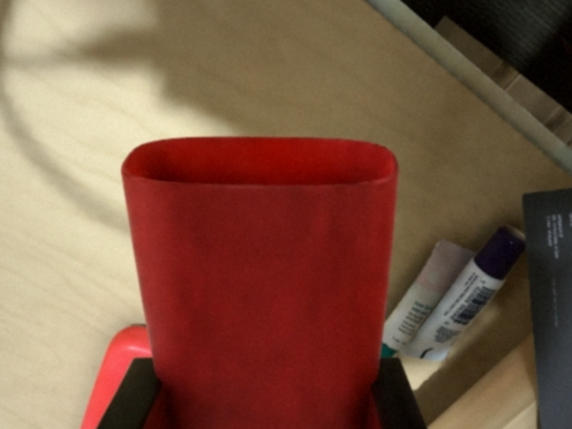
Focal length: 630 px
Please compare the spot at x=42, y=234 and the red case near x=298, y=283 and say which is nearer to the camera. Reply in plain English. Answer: The nearer to the camera, of the spot at x=42, y=234 and the red case near x=298, y=283, is the red case near x=298, y=283.
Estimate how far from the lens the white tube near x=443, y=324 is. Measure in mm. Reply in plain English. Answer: The distance between the lens and the white tube near x=443, y=324 is 301 millimeters.
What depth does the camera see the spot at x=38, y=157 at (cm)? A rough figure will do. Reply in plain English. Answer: The depth of the spot at x=38, y=157 is 27 centimeters.
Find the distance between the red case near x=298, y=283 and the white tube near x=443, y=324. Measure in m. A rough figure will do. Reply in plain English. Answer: The actual distance between the red case near x=298, y=283 and the white tube near x=443, y=324 is close to 0.22 meters.
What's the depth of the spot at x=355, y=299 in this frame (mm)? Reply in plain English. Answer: The camera is separated from the spot at x=355, y=299 by 98 millimeters.
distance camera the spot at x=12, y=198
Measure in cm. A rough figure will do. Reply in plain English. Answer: From the lens, the spot at x=12, y=198 is about 28 centimeters away.
